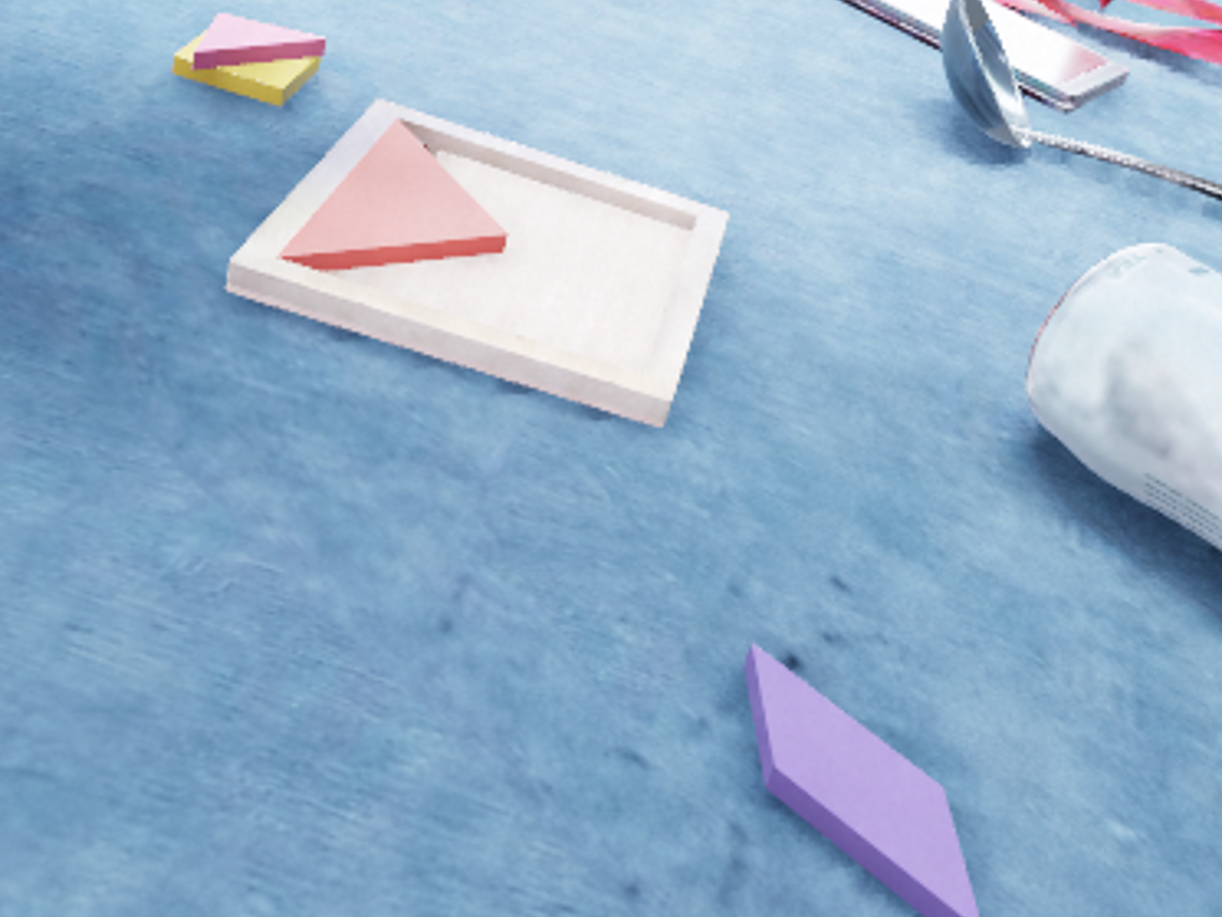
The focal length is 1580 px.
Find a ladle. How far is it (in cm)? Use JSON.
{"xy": [964, 47], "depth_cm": 61.6}
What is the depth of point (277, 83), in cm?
48.6
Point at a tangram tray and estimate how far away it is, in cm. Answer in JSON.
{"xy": [606, 304], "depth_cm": 44.2}
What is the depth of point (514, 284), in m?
0.436
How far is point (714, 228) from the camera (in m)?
0.487
